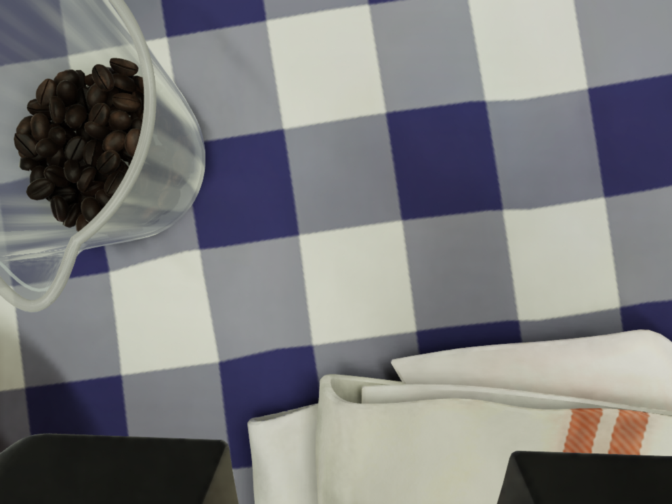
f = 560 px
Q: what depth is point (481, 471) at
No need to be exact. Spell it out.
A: nineteen centimetres
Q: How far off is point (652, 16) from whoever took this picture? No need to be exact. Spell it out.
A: twenty-two centimetres
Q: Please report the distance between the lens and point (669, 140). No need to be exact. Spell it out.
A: twenty-two centimetres
